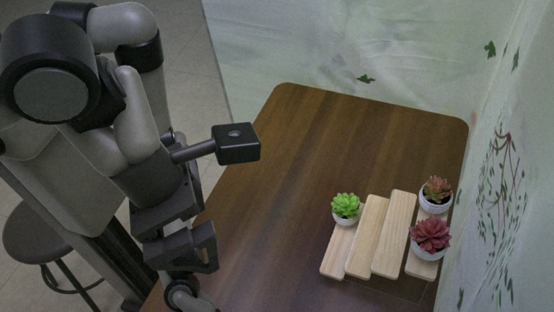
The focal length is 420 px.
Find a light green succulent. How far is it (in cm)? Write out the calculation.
Position in the image: (344, 211)
Edges: (345, 193), (345, 226)
Apparent size = 226 - 193 = 33 px
Real size ≈ 7.4 cm
Depth = focal length · real size / apparent size = 420 · 7.4 / 33 = 94.2 cm
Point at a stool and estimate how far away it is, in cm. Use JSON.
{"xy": [31, 230], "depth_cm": 145.1}
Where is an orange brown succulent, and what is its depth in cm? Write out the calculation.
Position in the image: (438, 198)
Edges: (426, 210), (446, 180)
Apparent size = √((446 - 426)² + (210 - 180)²) = 36 px
Real size ≈ 6.8 cm
Depth = focal length · real size / apparent size = 420 · 6.8 / 36 = 79.3 cm
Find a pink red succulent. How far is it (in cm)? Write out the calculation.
Position in the image: (433, 241)
Edges: (424, 221), (438, 259)
Apparent size = √((438 - 424)² + (259 - 221)²) = 40 px
Real size ≈ 6.9 cm
Depth = focal length · real size / apparent size = 420 · 6.9 / 40 = 72.5 cm
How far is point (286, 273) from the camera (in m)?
0.970
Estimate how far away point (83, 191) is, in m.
0.809
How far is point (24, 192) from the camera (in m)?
0.911
